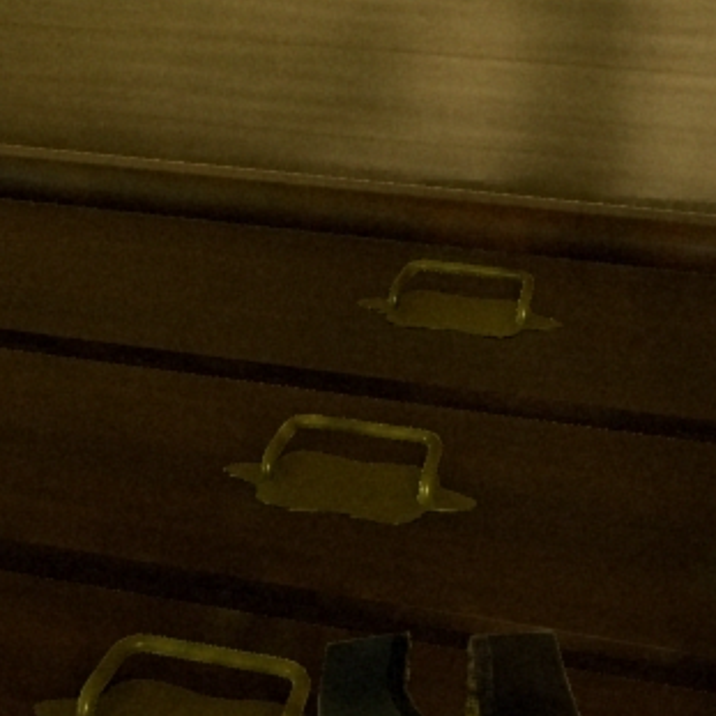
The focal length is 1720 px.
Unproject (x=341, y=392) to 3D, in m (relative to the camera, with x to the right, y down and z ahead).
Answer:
(-0.006, 0.014, 0.677)

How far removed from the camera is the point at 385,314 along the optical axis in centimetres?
74.2

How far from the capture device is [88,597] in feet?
1.70

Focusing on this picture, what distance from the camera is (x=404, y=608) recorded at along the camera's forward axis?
1.705ft

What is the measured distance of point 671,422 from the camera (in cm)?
65.2

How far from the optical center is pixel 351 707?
0.12m

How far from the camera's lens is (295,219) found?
86.0 cm

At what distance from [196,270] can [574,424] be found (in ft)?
0.71

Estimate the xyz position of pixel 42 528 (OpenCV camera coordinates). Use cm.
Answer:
(-10.3, 5.6, 55.7)

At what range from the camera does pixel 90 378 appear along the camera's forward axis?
672mm

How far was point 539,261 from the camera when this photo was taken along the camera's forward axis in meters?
0.81

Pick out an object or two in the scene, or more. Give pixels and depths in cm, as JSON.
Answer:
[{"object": "drawer", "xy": [12, 259], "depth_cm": 79.8}]
